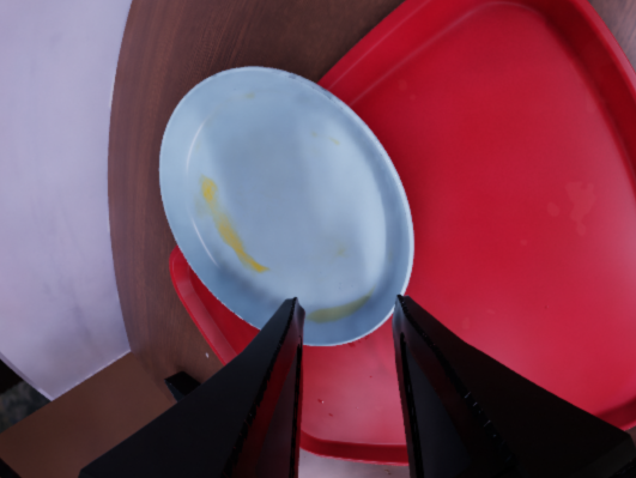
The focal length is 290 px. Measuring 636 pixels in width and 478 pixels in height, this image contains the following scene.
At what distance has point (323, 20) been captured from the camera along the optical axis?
0.435ft

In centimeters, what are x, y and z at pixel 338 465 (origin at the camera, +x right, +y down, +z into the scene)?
(2.8, 31.3, 31.4)

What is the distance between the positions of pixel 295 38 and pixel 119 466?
0.642ft

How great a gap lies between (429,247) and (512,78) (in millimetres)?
97

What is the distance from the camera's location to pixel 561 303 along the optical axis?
114mm

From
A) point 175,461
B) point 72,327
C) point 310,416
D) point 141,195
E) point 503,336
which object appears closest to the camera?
point 175,461

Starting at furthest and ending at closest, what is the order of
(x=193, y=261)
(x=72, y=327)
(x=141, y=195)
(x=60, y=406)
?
(x=60, y=406) → (x=72, y=327) → (x=141, y=195) → (x=193, y=261)

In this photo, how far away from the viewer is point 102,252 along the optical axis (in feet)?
1.571

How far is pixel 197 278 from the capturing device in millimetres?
299

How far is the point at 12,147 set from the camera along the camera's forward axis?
0.209 meters

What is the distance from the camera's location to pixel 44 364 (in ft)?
1.534

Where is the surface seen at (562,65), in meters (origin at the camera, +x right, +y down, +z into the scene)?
(0.109, -0.075, 0.078)

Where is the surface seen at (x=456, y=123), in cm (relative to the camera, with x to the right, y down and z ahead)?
(6.6, -5.4, 11.8)

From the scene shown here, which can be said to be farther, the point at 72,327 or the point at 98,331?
the point at 98,331

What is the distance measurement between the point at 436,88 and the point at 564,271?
11.3cm

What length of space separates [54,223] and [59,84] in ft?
0.771

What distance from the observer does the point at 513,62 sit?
0.301 feet

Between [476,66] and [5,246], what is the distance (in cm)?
59.8

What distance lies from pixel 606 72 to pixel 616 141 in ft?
0.108

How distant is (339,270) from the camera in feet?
0.592

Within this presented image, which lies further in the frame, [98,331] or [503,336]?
[98,331]

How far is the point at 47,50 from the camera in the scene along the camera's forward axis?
6.93 inches
